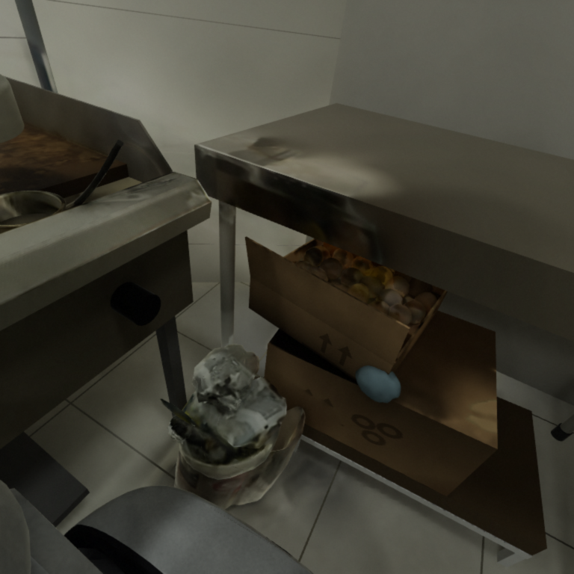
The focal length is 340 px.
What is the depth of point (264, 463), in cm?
87.3
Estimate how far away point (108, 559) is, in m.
0.680
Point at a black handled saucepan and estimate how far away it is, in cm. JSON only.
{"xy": [12, 201], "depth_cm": 47.4}
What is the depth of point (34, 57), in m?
1.056
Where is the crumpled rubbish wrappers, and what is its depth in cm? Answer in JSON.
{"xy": [226, 436], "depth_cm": 77.5}
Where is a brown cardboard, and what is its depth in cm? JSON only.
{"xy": [427, 406], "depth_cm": 78.4}
